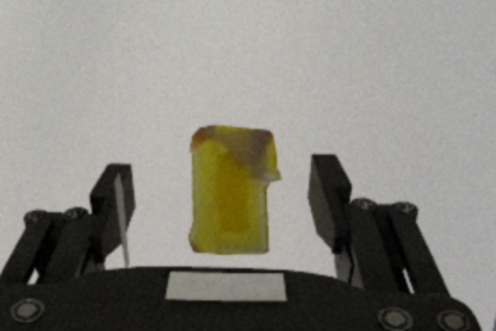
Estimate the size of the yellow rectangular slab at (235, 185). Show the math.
True size ≈ 4.2 cm
Opposite edges: (235, 127), (235, 254)
Size in the image = 254 − 127 = 127 px
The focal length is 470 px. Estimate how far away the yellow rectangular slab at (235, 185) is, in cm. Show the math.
Distance = focal length × true size / size in the image = 470 × 4.2 / 127 = 15.5 cm
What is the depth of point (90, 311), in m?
0.070
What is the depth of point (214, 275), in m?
0.080
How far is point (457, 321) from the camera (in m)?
0.067
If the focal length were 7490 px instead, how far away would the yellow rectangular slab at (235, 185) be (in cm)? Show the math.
Distance = focal length × true size / size in the image = 7490 × 4.2 / 127 = 247.7 cm
